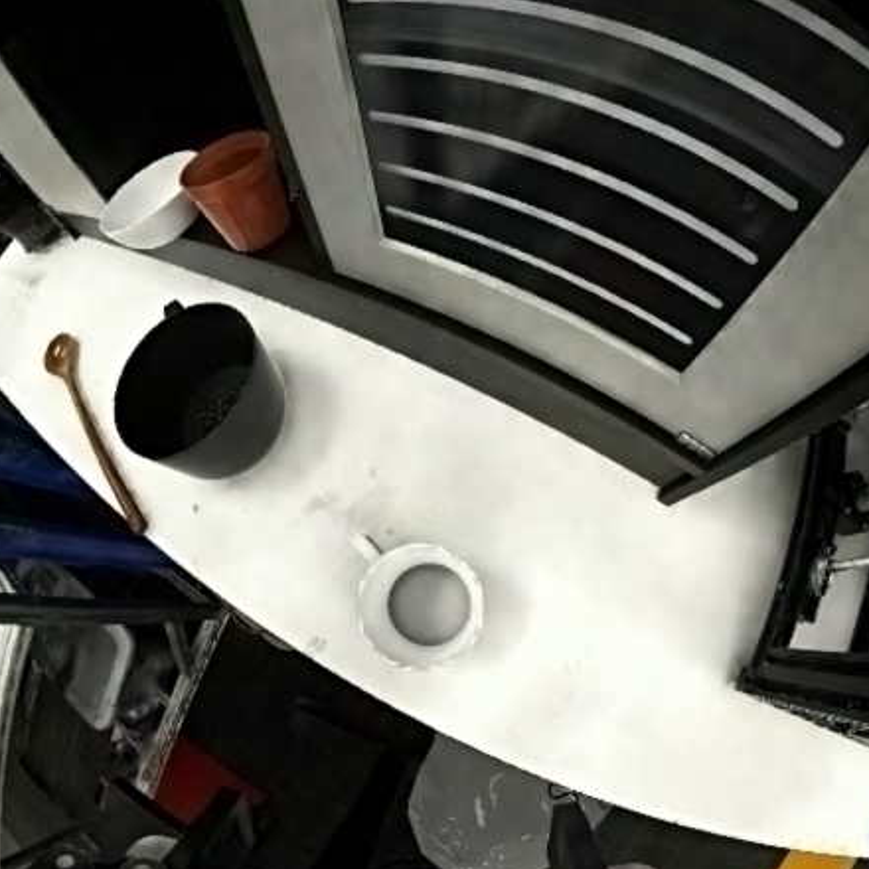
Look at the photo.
Right now, the orange cup @ [247, 212] is 36.0 centimetres from the gripper tips.
Right now, the black container @ [162, 401] is 35.9 centimetres from the gripper tips.
Right now, the white cup @ [421, 627] is 19.2 centimetres from the gripper tips.
Right now, the white bowl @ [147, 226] is 43.6 centimetres from the gripper tips.
Right now, the surface at [496, 682] is 19.6 centimetres from the gripper tips.
Right now, the surface at [230, 488] is 29.6 centimetres from the gripper tips.
The approach depth from the fingertips to the surface at [583, 652] is about 18.8 centimetres.
